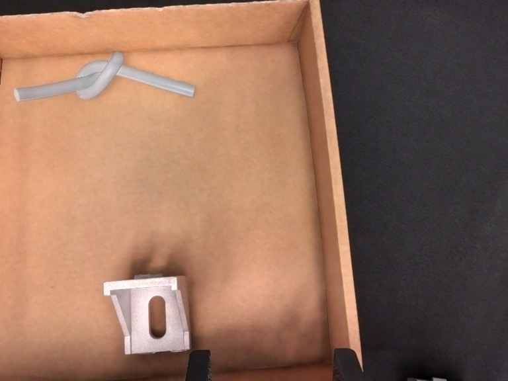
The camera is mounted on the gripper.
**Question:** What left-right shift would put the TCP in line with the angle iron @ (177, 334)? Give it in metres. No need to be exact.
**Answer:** 0.05 metres left, more or less.

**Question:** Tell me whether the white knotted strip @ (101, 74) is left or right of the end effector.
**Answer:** Going by the photo, left.

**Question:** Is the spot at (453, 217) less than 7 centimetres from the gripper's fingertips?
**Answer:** no

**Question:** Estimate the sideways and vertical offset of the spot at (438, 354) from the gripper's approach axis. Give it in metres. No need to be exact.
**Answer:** Move the gripper 0.10 metres right and 0.04 metres down.

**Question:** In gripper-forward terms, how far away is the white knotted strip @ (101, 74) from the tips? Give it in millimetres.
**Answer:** That'd be 119 millimetres.

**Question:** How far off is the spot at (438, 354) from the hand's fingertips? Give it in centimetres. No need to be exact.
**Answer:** Distance is 12 centimetres.

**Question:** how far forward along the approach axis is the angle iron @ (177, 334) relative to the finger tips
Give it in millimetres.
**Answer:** Roughly 60 millimetres ahead of the tips.

